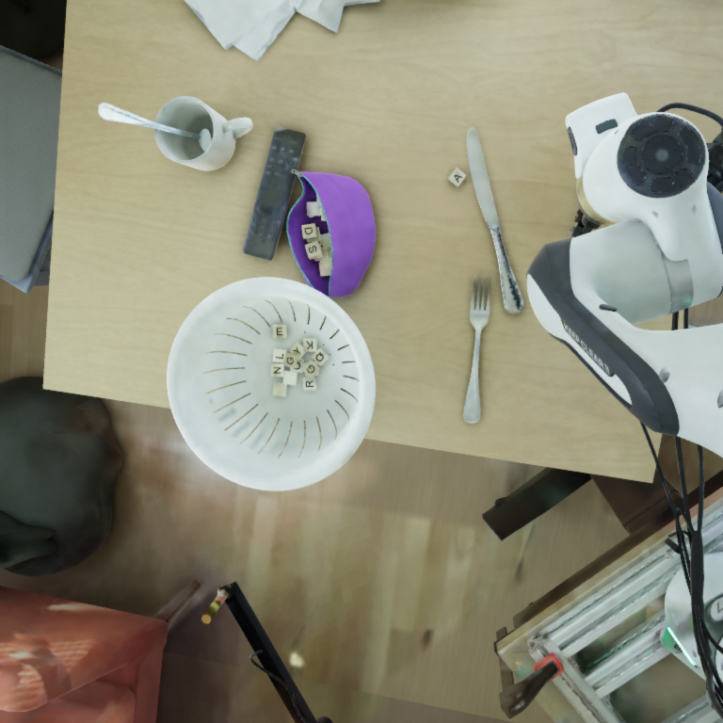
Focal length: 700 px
<question>Checking: how far is the black remote at x=278, y=162 from my camera right now, in millimeters? Digits only.</question>
<answer>960</answer>
<question>In the actual world, the silver fork at x=473, y=408 is how far from the butter knife at x=486, y=202, in millimeters? Digits only.</question>
<answer>282</answer>
<question>Compute the norm of the vector from the silver utensil at x=124, y=116 to the black remote at x=278, y=162. Report lengths in millimeters. Digits only.</question>
<answer>205</answer>
